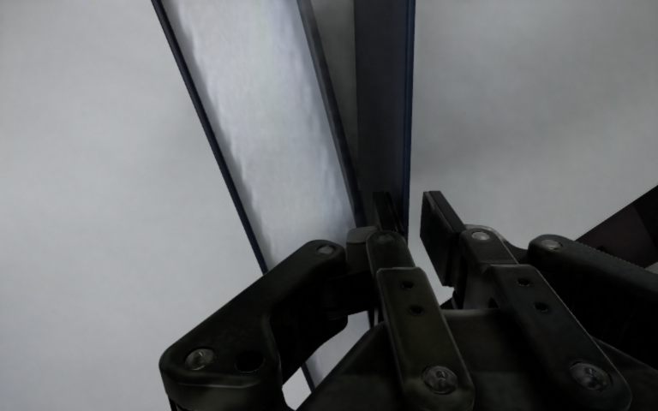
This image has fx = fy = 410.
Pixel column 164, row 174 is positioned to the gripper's left.
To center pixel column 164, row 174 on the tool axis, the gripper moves 19.1 centimeters to the left and 6.4 centimeters down.
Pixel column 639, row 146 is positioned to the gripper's right.
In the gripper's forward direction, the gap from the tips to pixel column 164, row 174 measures 22.3 centimeters.
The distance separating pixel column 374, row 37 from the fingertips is 9.5 centimeters.
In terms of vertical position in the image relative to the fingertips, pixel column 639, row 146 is further up.
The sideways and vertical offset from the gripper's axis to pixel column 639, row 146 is 26.6 centimeters to the right and 3.7 centimeters down.
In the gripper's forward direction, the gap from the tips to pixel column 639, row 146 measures 22.3 centimeters.
